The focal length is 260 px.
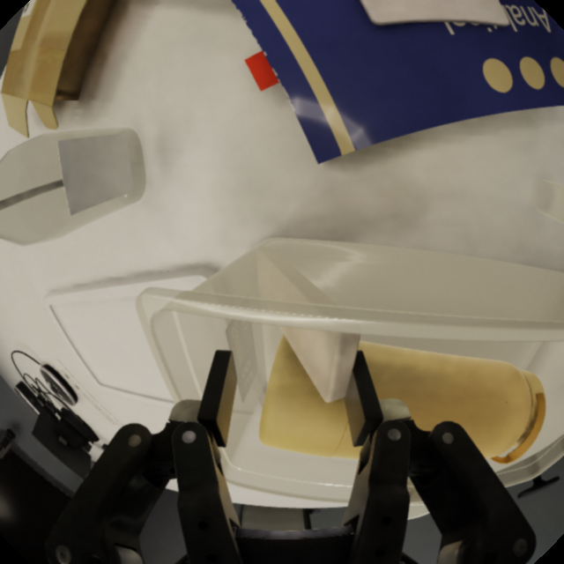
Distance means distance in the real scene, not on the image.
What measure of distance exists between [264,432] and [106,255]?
22.3 centimetres

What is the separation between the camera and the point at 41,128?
0.17 metres

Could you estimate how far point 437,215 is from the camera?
0.487 ft

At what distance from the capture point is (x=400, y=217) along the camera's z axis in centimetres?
15.5

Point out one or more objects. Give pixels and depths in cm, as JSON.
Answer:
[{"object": "brown cardboard box", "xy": [70, 86], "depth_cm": 12.8}, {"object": "black electronics", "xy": [67, 446], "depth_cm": 53.6}]

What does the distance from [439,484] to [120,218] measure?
0.27 meters

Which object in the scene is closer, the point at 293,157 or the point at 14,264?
the point at 293,157

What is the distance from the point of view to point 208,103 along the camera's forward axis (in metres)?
0.14

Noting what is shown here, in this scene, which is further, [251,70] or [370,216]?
[370,216]

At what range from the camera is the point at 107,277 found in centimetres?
23.8

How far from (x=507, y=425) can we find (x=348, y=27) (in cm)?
25.8

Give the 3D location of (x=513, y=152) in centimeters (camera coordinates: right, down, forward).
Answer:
(15.8, -8.8, 11.2)

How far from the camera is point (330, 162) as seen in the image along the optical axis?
0.489 ft

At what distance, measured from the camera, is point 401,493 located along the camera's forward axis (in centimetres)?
4.7

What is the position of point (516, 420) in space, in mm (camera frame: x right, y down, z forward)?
(174, 103, 117)

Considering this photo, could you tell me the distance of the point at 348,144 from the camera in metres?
0.10

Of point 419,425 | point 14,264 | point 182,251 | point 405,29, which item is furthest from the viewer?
point 14,264

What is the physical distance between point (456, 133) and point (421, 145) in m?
0.03
